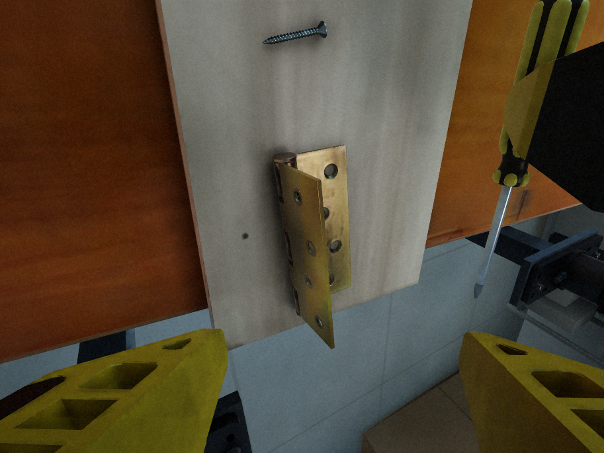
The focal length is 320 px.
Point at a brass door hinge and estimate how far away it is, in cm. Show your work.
Position in the image: (311, 281)
Endpoints: (309, 150), (334, 347)
Size in pixels = √((334 − 309)² + (347 − 150)²) = 199 px
Real size ≈ 11.1 cm
Depth = focal length × real size ÷ size in pixels = 320 × 11.1 ÷ 199 = 17.8 cm
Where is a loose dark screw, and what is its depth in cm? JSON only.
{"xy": [323, 32], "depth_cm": 14.6}
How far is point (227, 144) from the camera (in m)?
0.150
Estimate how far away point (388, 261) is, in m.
0.246
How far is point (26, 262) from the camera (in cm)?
15.8
